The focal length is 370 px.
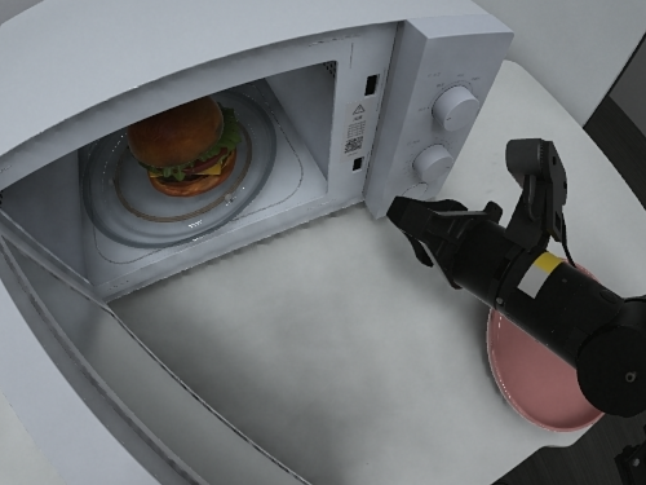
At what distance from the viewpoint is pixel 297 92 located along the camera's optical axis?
37.5cm

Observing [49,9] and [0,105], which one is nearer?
[0,105]

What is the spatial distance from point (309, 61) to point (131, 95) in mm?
119

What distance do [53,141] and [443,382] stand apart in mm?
400

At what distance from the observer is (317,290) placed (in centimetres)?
39.5

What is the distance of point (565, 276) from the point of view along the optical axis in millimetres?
198

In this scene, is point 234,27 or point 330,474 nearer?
point 234,27

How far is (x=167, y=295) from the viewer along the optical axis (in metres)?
0.39

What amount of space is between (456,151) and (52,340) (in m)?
0.38

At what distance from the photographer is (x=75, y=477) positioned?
89 millimetres

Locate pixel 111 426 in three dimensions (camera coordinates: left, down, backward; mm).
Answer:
(79, 68, -109)

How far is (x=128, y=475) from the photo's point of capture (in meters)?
0.09

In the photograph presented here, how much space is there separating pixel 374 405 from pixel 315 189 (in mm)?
235

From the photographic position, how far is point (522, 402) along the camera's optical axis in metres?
0.33

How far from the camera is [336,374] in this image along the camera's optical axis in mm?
353

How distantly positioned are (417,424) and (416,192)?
0.25m

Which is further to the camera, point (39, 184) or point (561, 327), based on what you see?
point (39, 184)

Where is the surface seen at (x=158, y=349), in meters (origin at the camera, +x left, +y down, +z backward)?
(0.178, 0.115, -0.356)

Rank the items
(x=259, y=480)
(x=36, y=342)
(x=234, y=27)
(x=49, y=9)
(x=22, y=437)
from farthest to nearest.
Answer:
(x=22, y=437) > (x=49, y=9) > (x=234, y=27) > (x=259, y=480) > (x=36, y=342)

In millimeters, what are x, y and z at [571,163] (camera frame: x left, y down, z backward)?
(-416, -135, -508)

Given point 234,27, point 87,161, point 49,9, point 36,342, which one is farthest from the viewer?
point 87,161

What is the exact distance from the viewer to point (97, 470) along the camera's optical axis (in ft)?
0.30

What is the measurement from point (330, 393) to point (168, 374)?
0.517 feet
